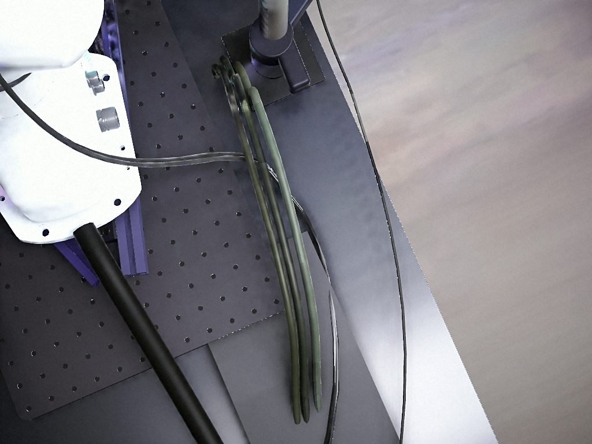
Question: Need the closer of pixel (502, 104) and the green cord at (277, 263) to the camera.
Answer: green cord at (277, 263)

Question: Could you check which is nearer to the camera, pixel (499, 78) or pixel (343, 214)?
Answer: pixel (343, 214)

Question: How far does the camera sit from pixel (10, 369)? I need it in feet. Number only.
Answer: 3.7

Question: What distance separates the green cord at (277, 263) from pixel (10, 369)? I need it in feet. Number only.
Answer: 1.0

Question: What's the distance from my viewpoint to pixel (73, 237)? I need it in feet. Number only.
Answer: 3.6

